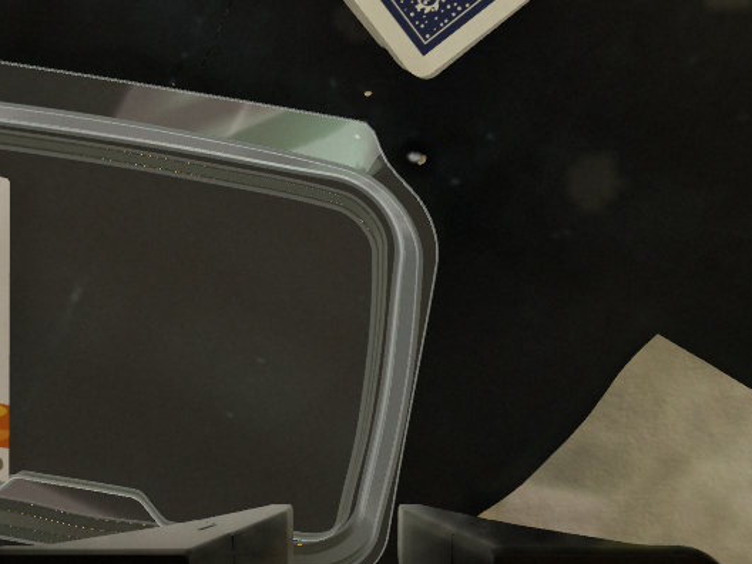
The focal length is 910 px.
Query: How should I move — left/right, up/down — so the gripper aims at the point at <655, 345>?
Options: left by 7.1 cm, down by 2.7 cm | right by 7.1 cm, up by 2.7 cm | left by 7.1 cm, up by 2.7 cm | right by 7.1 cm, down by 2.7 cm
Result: right by 7.1 cm, up by 2.7 cm
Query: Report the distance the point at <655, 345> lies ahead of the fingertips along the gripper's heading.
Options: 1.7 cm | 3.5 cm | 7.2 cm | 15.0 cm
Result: 3.5 cm
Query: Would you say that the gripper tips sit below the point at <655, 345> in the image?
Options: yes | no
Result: yes
